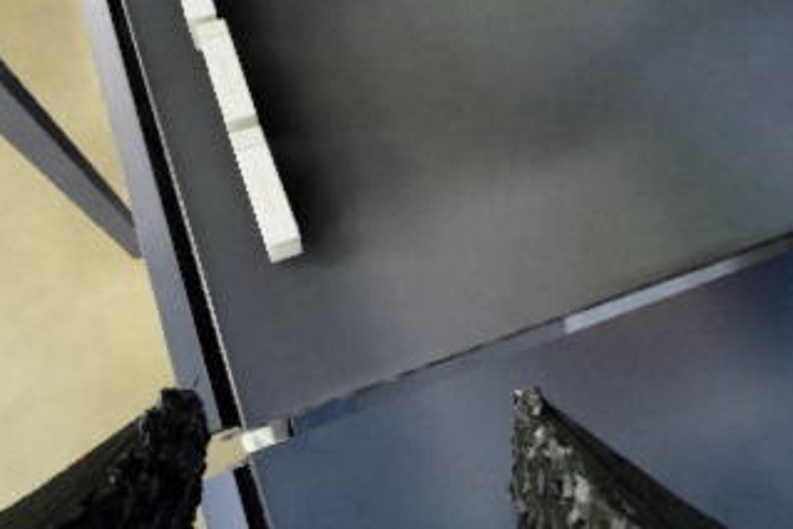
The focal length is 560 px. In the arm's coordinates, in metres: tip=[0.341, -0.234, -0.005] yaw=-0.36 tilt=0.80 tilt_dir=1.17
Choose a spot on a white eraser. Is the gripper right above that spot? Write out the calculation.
White eraser: at (217, 50)
Going straight down, the gripper lands at: (343, 428)
Error right in the image ≈ -0.047 m
Error up in the image ≈ 0.123 m
Image right, in the arm's axes = (cos(yaw), sin(yaw)) = (cos(-0.36), sin(-0.36)) = (0.936, -0.352)
Image up, in the arm's axes = (-sin(yaw), cos(yaw)) = (0.352, 0.936)
Move = error right · image right + error up · image up = -0.047 · (0.936, -0.352) + 0.123 · (0.352, 0.936) = (-0.001, 0.132) m
Goal = tip + move = (0.341, -0.234) + (-0.001, 0.132) = (0.340, -0.102) m
Length of the move = √((-0.001)² + 0.132²) = 0.132 m
Lined up (within 0.02 m)? 0.132 ≥ 0.02, so no
